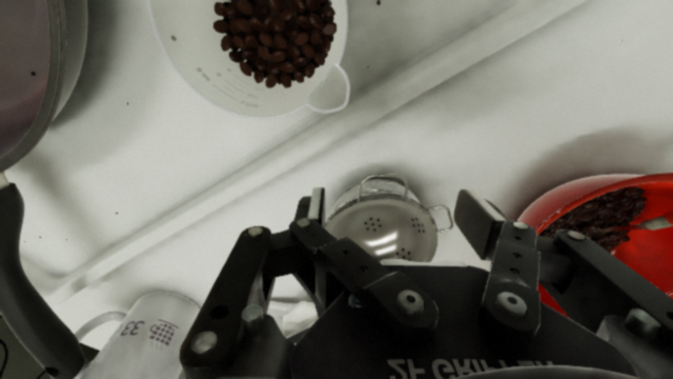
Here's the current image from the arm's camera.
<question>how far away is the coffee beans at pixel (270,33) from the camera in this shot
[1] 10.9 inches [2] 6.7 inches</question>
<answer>2</answer>
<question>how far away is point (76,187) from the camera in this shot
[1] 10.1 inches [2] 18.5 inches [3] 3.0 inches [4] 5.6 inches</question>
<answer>1</answer>
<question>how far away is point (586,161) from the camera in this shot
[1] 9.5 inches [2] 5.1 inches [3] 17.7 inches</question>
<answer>1</answer>
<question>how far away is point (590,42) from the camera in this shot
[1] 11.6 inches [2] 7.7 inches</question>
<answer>2</answer>
